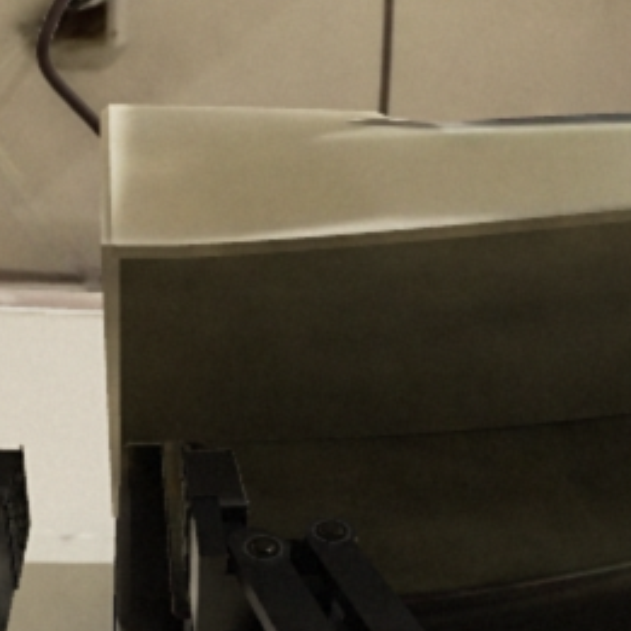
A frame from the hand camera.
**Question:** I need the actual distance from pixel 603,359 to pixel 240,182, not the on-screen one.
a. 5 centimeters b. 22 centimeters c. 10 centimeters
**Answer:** b

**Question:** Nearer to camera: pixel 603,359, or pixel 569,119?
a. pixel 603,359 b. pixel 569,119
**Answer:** b

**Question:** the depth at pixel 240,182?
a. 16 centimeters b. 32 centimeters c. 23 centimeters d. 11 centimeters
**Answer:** d

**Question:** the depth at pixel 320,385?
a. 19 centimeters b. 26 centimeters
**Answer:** b

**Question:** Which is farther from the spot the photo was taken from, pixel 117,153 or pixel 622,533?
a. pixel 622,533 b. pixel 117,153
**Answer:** a

